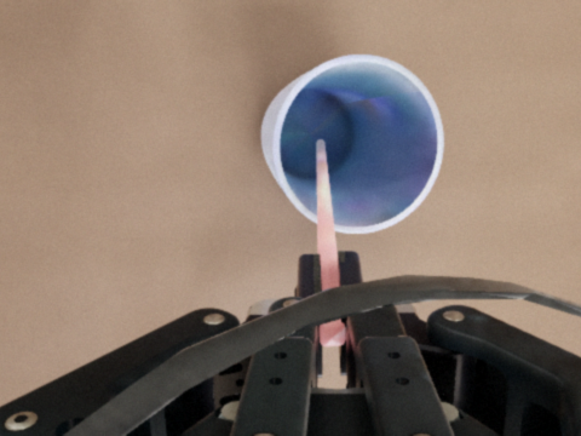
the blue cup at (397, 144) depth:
33.7 cm
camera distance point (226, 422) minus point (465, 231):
-30.5 cm
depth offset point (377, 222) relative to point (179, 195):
-8.1 cm
